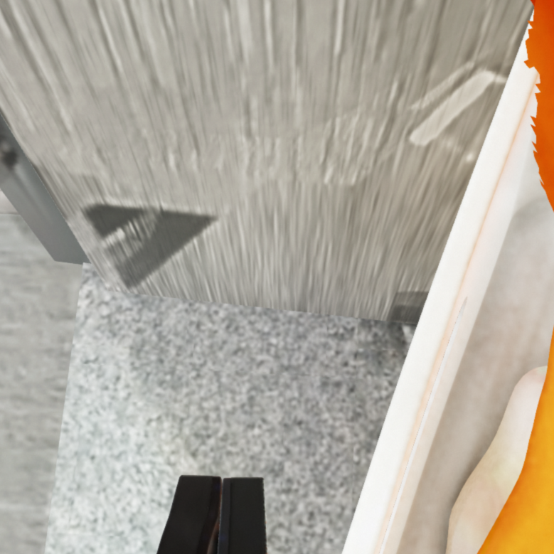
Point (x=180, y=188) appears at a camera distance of 75 centimetres.
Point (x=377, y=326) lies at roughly 104 centimetres from the camera.
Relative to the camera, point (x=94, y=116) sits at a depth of 64 centimetres.
